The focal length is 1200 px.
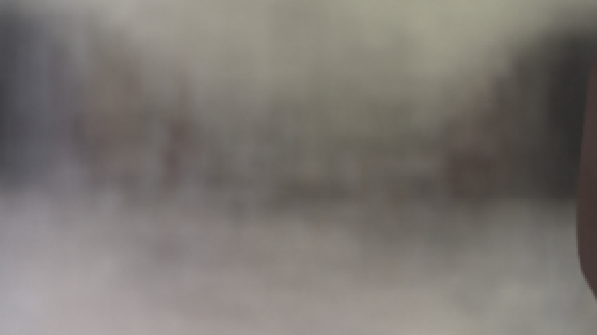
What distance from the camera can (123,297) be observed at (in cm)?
17.9

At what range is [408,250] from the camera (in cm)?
17.8

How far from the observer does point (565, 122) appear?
17.7 cm

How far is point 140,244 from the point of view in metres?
0.178

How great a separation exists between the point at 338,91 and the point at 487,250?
0.032m

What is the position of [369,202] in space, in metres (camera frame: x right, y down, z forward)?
(0.010, 0.005, 0.178)

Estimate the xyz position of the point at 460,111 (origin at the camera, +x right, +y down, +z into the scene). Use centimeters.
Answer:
(2.4, -0.8, 17.7)

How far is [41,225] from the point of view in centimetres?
17.8

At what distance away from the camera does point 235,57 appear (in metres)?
0.176

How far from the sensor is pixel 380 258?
0.178 metres

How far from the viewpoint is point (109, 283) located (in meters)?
0.178

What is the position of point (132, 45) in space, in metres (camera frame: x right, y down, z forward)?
(-0.024, -0.018, 0.176)

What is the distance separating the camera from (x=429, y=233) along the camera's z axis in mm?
178

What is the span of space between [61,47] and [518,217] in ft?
0.237
